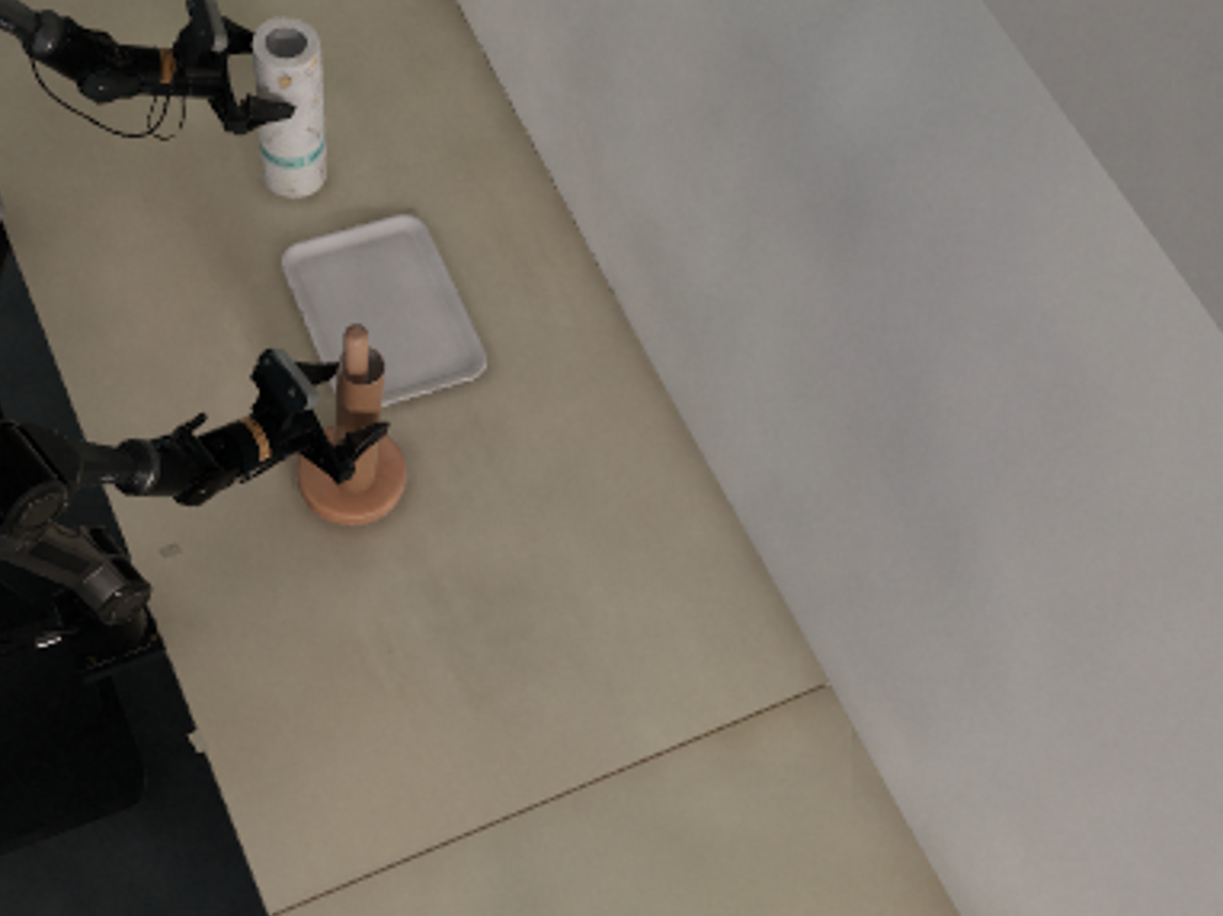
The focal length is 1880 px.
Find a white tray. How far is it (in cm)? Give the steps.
Position in the image: (427, 357)
Opposite edges: (313, 340), (453, 281)
Size in the image = √((453 − 313)² + (340 − 281)²) = 152 px
Physical size ≈ 19.7 cm
Depth = focal length × physical size ÷ size in the image = 1880 × 19.7 ÷ 152 = 243.7 cm
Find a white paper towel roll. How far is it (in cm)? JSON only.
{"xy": [296, 177], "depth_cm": 240.4}
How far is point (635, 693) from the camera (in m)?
2.134
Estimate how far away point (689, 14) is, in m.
1.938
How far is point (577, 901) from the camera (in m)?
2.014
